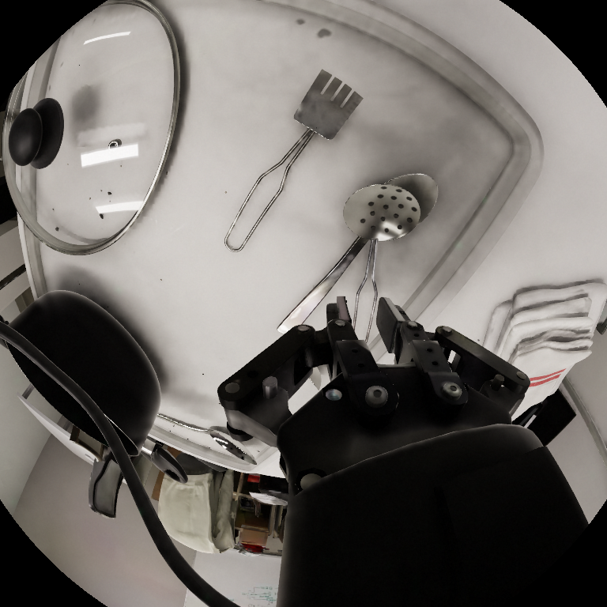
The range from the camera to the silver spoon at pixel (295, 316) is 8.2 in.
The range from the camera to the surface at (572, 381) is 17.0 in.
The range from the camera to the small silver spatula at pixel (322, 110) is 4.6 in.
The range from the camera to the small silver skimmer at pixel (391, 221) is 6.0 in.
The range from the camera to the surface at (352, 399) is 2.9 in.
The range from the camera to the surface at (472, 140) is 4.5 in.
